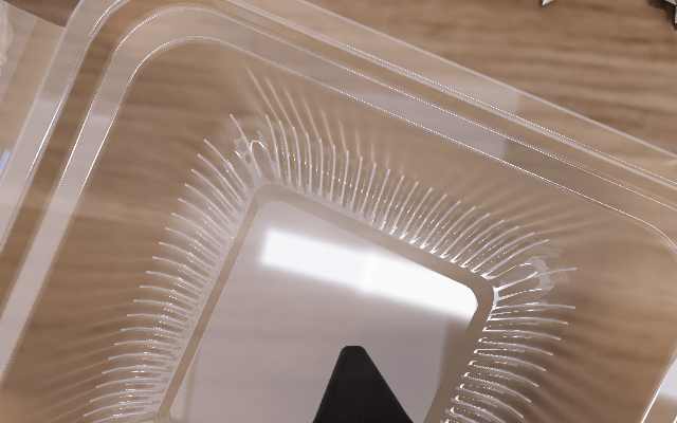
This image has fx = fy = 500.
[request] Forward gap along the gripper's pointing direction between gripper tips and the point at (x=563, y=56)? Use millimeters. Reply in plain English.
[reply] In the pointing direction, the distance still to close between the jaws and the point at (x=563, y=56) is 42 millimeters.
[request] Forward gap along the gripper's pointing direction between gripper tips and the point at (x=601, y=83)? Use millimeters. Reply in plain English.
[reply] In the pointing direction, the distance still to close between the jaws and the point at (x=601, y=83) is 39 millimeters.
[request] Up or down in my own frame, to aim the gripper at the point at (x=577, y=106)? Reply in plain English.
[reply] To aim directly at the point at (x=577, y=106), the end effector must shift, in its own frame, up.
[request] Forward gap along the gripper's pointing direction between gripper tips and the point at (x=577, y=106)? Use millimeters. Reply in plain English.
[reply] In the pointing direction, the distance still to close between the jaws and the point at (x=577, y=106) is 37 millimeters.
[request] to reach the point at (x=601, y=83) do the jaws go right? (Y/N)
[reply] Y
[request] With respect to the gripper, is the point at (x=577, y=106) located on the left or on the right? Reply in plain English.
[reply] In the photo, the point at (x=577, y=106) is found to the right of the gripper.
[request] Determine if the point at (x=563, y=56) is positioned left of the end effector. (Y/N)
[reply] N
